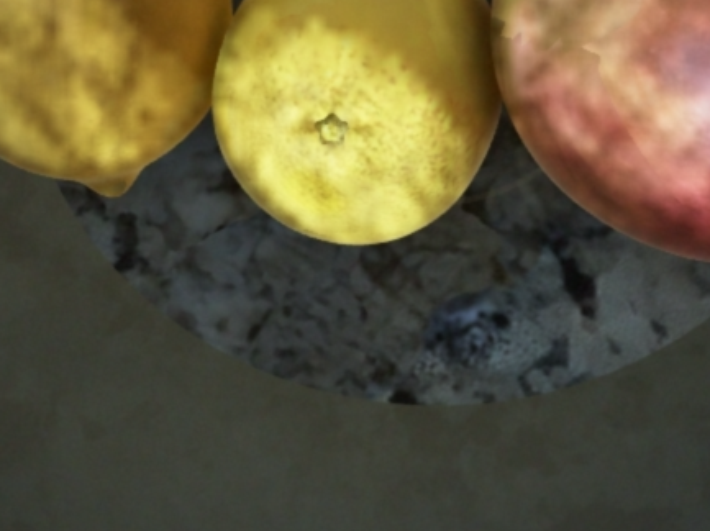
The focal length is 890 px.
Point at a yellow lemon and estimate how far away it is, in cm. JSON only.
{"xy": [361, 110], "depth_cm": 13.9}
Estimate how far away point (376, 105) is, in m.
0.139
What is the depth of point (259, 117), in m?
0.143
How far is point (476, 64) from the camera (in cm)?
14.6
